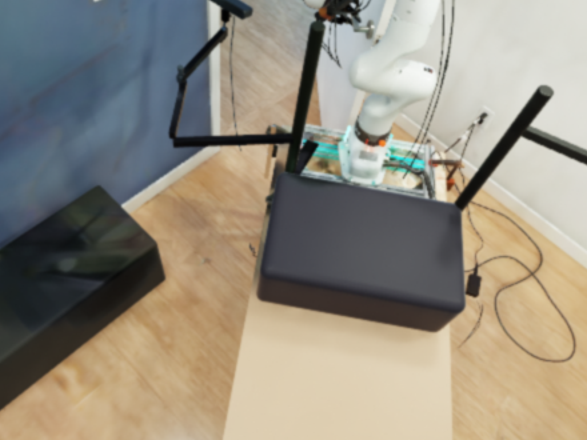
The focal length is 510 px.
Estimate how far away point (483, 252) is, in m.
2.517
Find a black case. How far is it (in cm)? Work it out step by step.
Pixel: (71, 251)
Endpoints: (0, 248), (72, 353)
Span in the image = sqrt((72 - 0)**2 + (353 - 248)**2) = 127 px
Actual span ~ 50.4 cm
Depth = focal length * actual span / span in the image = 510 * 50.4 / 127 = 202.4 cm
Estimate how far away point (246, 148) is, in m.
2.714
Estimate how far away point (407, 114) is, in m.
2.799
